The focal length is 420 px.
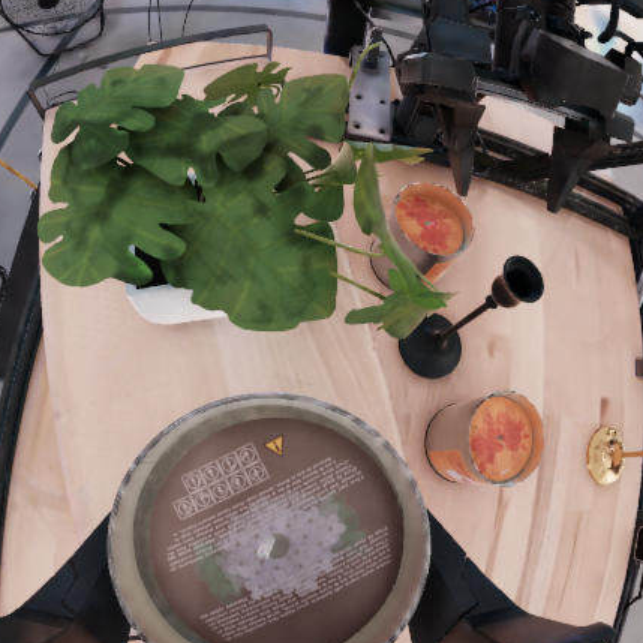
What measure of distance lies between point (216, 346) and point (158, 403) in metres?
0.046

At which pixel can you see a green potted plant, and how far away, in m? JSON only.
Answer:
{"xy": [209, 270], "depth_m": 0.154}

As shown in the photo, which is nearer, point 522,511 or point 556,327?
point 522,511

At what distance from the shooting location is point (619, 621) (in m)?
0.342

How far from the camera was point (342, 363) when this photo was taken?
23.8cm

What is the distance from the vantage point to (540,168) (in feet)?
1.471

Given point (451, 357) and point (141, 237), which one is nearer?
point (141, 237)

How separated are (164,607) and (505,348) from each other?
0.414 m

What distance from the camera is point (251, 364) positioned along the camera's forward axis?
0.230 m

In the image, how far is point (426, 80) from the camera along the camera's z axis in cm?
22.6

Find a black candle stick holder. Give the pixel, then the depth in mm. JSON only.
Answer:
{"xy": [522, 282], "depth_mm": 267}

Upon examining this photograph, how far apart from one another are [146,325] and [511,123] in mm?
581

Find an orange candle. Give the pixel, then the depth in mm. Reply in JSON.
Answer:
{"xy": [435, 263], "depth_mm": 353}

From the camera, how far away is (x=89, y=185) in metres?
0.134

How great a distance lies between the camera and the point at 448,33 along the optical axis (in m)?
0.328

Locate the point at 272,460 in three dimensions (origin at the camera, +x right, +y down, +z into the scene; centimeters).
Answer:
(-1.2, 3.6, 10.3)

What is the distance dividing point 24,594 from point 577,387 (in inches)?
25.12

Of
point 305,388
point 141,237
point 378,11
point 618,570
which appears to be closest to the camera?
point 141,237

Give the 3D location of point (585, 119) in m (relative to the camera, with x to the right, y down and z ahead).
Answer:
(0.202, -0.156, 0.252)

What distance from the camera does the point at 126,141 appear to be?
4.85 inches
